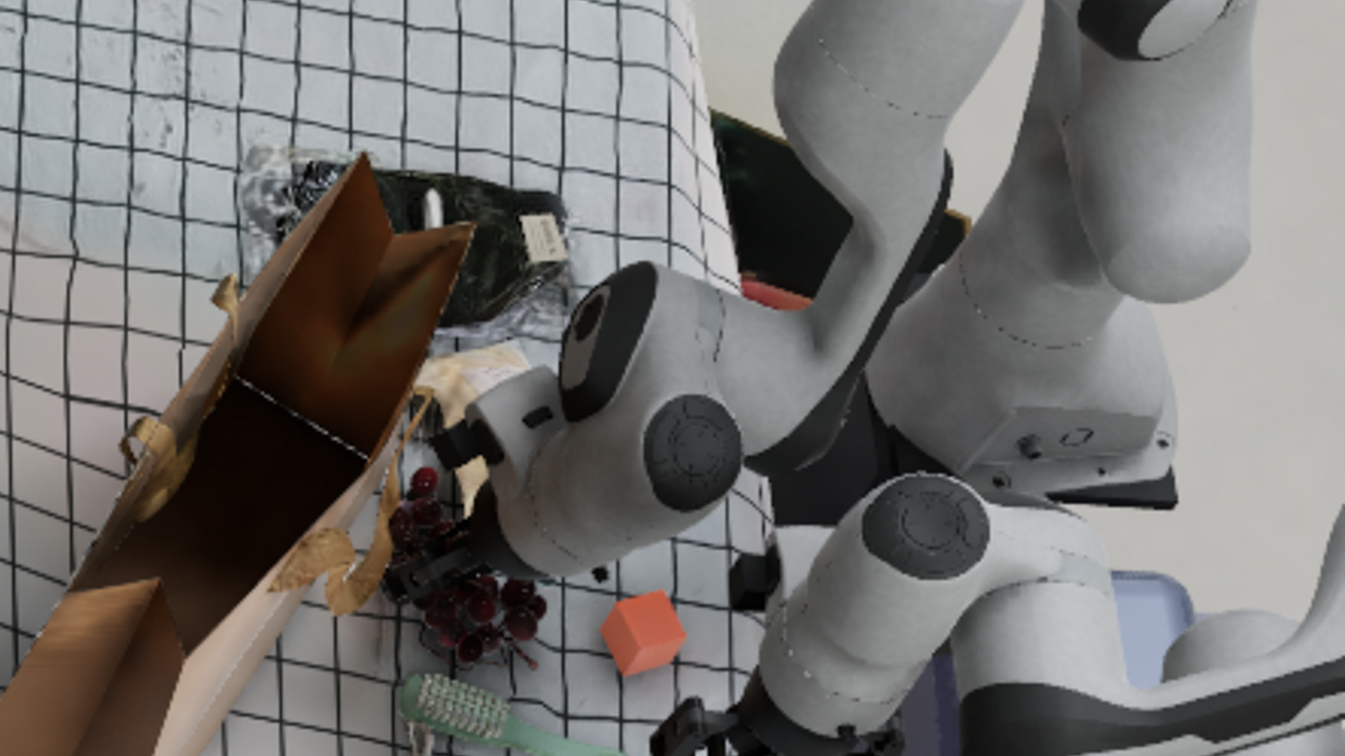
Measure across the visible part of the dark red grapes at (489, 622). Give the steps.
Physical span ~ 7.5 cm
Edges: (425, 622), (540, 622)
Span in pixels = 540 - 425 = 115 px
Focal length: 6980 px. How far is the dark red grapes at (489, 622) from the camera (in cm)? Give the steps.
Distance = focal length * physical span / span in pixels = 6980 * 7.5 / 115 = 455.2 cm
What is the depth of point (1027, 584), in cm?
396.3
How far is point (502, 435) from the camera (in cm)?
437.7
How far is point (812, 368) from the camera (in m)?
4.340
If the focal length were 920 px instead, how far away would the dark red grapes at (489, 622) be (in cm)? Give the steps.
Distance = focal length * physical span / span in pixels = 920 * 7.5 / 115 = 60.0 cm
